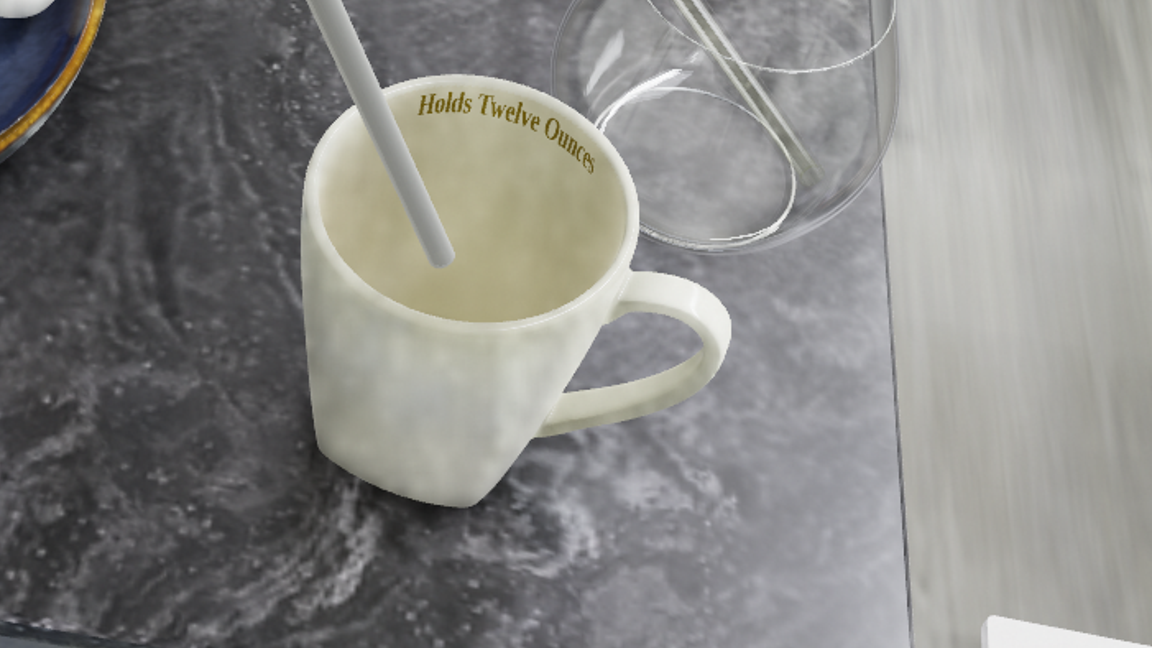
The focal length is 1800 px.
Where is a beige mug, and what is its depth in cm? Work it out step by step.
Pixel: (474, 377)
Edges: (307, 356), (635, 193)
Apparent span = √((635 − 307)² + (356 − 193)²) = 366 px
True span ≈ 10.4 cm
Depth = focal length × true span ÷ apparent span = 1800 × 10.4 ÷ 366 = 51.1 cm
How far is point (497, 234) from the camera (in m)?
0.567
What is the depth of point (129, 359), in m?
0.583
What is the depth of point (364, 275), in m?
0.572
